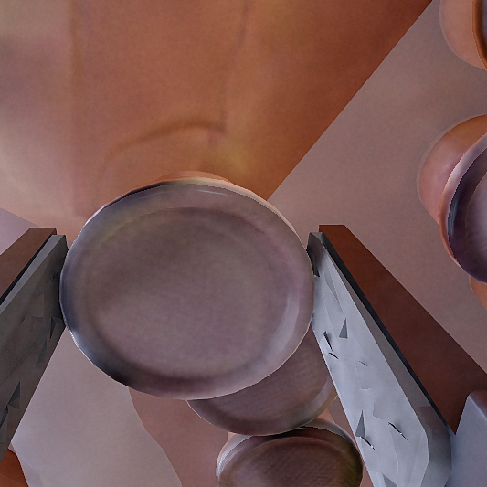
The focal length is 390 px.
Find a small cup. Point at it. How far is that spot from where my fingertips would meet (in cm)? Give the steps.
Where the fingertips would meet: at (188, 268), depth ≈ 7.1 cm
Small cup: at (163, 296), depth ≈ 6.4 cm
Forward = object depth − fingertip depth = 6.4 − 7.1 = -0.7 cm
Right of the fingertips ≈ -0.4 cm
Down from the fingertips ≈ 0.3 cm
Total distance = √(forward² + right² + down²) = √((-0.7)² + (-0.4)² + 0.3²) = 0.9 cm
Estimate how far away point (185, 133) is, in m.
0.100
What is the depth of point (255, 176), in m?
0.105
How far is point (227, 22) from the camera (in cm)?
9.1
